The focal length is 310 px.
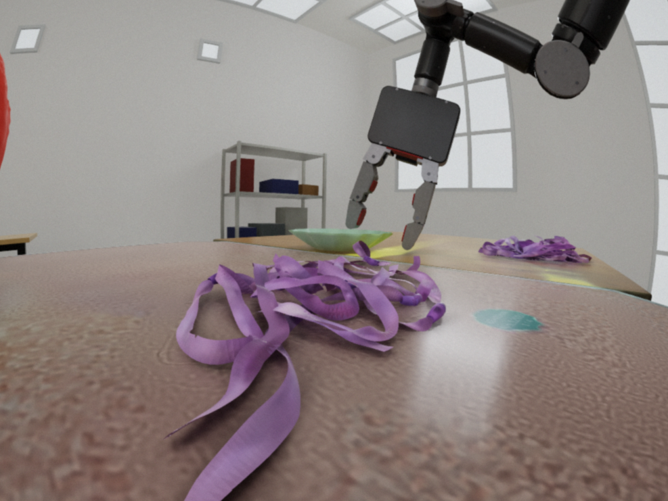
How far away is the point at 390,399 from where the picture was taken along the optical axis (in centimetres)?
9.7

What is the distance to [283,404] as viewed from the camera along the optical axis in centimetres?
8.6

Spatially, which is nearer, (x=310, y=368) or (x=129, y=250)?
(x=310, y=368)

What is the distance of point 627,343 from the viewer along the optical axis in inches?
4.72

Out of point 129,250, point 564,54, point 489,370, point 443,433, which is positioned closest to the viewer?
point 443,433

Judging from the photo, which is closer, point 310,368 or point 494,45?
point 310,368

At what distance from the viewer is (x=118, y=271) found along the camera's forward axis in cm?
29.1

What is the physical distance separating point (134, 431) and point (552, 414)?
0.132 meters

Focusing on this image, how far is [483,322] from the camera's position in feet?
0.579

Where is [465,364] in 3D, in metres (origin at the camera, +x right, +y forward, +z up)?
(0.058, 0.122, -0.049)

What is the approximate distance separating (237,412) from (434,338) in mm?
107

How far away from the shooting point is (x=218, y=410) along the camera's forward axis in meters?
0.085

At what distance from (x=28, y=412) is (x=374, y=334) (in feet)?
0.480

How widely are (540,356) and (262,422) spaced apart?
0.128m

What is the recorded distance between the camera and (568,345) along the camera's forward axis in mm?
131

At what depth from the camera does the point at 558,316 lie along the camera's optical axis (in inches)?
7.09

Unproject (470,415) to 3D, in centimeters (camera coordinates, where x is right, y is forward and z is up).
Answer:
(4.5, 8.5, -5.3)

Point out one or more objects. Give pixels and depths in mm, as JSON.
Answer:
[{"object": "purple ribbon", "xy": [252, 445], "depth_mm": 65}, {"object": "fluted dish", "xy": [332, 237], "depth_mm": 496}]
